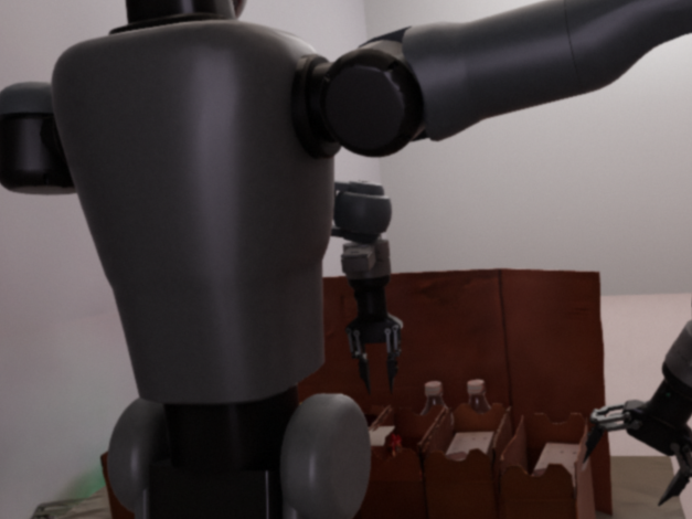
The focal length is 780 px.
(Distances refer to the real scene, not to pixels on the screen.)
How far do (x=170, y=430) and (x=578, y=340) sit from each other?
775 mm

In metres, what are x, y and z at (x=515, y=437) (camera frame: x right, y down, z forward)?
(0.275, 0.288, 1.228)

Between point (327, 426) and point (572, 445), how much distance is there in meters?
0.642

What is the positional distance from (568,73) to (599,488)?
3.036 feet

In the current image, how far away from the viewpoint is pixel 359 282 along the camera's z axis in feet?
4.041

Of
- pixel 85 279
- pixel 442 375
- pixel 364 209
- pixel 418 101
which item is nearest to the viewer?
pixel 418 101

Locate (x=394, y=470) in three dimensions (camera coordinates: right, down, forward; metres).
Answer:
(0.079, 0.340, 1.238)

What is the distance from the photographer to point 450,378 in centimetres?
151.2

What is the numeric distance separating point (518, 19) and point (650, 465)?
114.7 cm

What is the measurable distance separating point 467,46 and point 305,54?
7.04 inches

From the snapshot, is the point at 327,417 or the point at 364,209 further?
the point at 364,209

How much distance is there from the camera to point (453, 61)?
68.1cm

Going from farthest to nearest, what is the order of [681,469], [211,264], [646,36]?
[681,469] > [211,264] > [646,36]

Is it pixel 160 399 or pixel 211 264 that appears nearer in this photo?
pixel 211 264

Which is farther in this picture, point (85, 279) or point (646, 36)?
point (85, 279)

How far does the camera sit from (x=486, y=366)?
1.481 m

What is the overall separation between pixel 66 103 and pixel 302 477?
43.4 centimetres

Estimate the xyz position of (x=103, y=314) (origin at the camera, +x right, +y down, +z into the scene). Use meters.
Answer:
(-0.834, 0.190, 2.749)

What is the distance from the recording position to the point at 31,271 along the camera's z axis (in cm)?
243.0

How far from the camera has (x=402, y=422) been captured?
1456mm

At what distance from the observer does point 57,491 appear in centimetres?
246.9

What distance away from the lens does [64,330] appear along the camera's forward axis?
8.375ft

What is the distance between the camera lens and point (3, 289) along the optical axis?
2.317 metres
